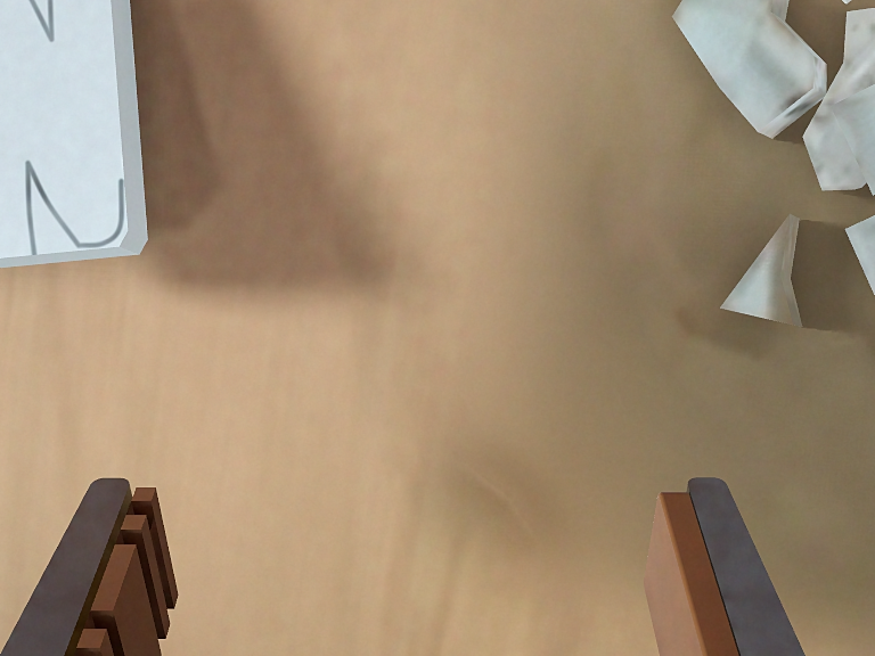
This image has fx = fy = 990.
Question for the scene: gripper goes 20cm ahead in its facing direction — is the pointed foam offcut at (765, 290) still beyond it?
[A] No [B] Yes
A
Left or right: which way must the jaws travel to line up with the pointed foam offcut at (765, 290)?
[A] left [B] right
B
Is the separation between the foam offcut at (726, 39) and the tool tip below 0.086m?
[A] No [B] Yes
A
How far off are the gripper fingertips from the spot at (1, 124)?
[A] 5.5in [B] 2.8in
A
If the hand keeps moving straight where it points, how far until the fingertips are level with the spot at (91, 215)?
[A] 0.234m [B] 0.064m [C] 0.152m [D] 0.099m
D
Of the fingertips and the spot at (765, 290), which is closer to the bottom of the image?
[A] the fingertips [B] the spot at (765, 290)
A
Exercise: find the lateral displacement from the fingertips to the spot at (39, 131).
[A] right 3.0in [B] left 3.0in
B
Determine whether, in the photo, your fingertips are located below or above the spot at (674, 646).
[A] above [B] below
A
